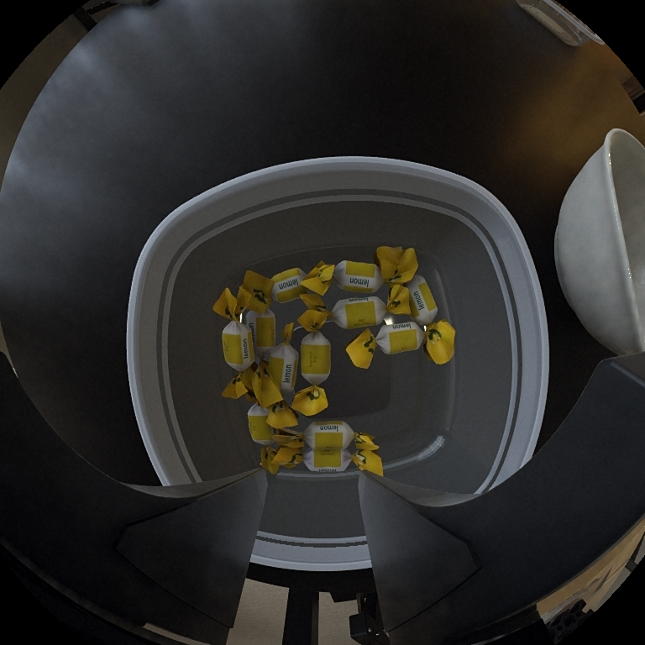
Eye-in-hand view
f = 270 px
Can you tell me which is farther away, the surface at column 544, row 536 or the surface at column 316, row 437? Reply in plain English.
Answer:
The surface at column 316, row 437.
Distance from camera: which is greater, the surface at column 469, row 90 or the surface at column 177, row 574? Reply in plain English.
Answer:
The surface at column 469, row 90, I'd say.
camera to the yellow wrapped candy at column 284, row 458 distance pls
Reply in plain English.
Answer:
I'd estimate 132 mm.
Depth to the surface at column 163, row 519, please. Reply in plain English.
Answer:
Roughly 33 mm from the viewpoint.
